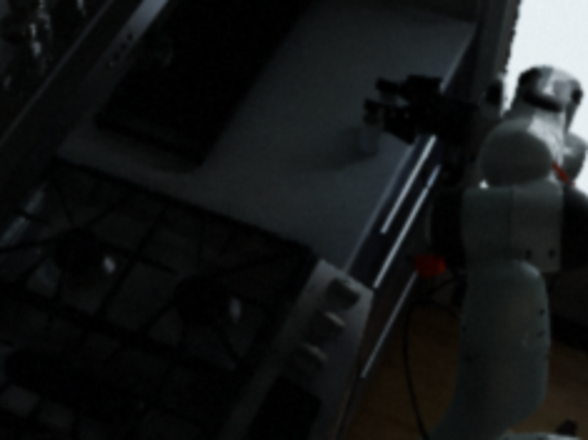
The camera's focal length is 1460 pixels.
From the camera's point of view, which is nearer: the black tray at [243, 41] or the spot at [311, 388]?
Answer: The spot at [311, 388].
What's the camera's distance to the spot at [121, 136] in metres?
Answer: Approximately 2.60m.
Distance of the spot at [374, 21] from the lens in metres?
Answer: Approximately 2.81m.
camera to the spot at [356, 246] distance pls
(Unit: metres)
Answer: Approximately 2.46m.
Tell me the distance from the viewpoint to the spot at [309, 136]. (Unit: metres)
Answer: Approximately 2.61m.
